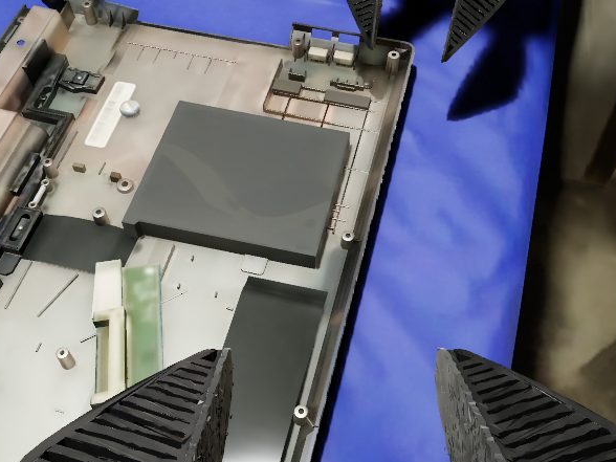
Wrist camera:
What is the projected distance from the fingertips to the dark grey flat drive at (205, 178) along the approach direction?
Around 0.238 metres.
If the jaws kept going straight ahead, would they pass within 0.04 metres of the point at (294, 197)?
No.
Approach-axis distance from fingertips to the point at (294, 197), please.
Around 0.228 metres.
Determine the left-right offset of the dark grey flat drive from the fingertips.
Left: 0.059 metres.
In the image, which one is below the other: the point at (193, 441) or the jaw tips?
The point at (193, 441).
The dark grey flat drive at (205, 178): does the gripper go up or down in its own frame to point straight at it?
Down.
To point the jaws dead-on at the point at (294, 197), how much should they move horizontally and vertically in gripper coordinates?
Left: 0.012 metres; down: 0.062 metres.
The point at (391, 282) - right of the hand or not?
Yes.
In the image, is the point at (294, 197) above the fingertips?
Yes.
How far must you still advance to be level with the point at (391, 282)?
Around 0.202 metres.
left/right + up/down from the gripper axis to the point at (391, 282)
Right: 0.038 metres; down: 0.098 metres.
